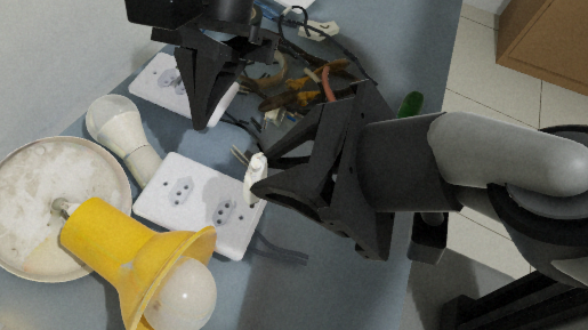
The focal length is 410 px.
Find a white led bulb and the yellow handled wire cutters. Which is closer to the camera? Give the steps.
White led bulb: at (111, 118), depth ≈ 43.9 cm
Yellow handled wire cutters: at (289, 94), depth ≈ 53.9 cm
Comparison: 43.9 < 53.9
Closer to the camera: white led bulb
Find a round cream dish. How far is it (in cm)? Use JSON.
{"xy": [64, 203], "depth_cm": 37.4}
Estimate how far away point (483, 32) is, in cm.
192.6
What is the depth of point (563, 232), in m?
0.16
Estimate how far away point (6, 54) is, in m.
0.62
